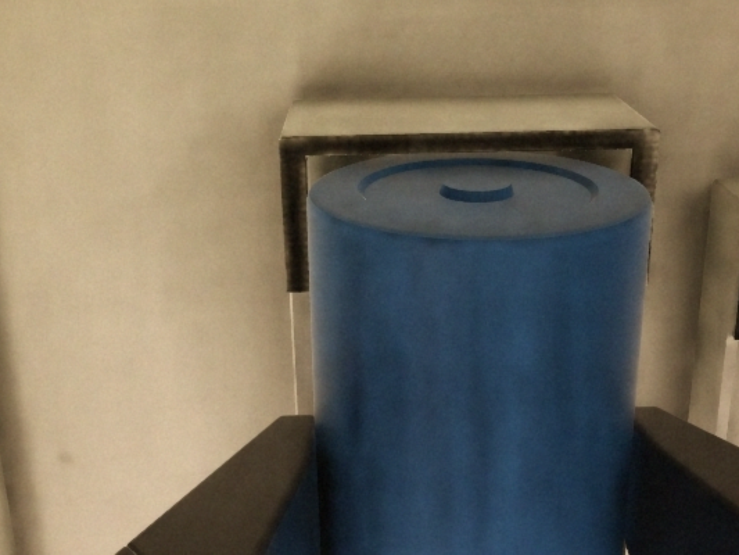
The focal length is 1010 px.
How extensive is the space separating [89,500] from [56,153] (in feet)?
0.166

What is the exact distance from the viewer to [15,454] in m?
0.142

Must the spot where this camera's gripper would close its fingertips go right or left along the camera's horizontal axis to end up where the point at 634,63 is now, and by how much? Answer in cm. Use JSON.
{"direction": "right", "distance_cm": 2.3}

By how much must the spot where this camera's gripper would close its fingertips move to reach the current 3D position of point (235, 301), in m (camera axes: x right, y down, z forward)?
(-0.026, -0.016, 0.022)

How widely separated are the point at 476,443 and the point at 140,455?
69 mm

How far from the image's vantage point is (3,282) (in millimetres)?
132

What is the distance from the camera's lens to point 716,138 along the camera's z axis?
12.6 centimetres

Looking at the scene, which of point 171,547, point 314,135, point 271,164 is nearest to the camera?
point 171,547

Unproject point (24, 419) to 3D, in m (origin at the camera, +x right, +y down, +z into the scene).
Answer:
(-0.048, 0.020, 0.140)

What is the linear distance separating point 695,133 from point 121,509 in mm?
93

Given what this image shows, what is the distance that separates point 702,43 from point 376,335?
6.2 cm

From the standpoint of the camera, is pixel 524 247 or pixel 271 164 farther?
pixel 271 164

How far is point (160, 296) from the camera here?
133 millimetres

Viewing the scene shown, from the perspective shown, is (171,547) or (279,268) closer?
(171,547)

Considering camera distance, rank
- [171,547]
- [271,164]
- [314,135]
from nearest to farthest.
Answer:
[171,547] < [314,135] < [271,164]

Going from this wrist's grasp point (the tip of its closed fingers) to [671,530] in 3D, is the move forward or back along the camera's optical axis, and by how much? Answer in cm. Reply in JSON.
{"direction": "back", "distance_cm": 2.0}

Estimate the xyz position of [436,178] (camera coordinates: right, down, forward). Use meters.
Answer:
(0.007, -0.010, 0.102)

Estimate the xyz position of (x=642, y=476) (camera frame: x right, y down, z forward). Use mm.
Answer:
(27, 19, 99)

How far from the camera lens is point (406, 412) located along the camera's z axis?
0.089m

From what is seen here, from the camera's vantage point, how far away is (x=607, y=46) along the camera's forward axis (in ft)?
0.401

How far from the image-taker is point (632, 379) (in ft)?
0.311

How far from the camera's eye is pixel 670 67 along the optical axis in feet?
0.404

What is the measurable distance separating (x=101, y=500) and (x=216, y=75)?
63 mm

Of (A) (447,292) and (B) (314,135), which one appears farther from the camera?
(B) (314,135)

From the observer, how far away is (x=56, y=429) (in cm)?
14.0

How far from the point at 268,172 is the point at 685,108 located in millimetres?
52

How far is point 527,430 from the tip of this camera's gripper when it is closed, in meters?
0.025
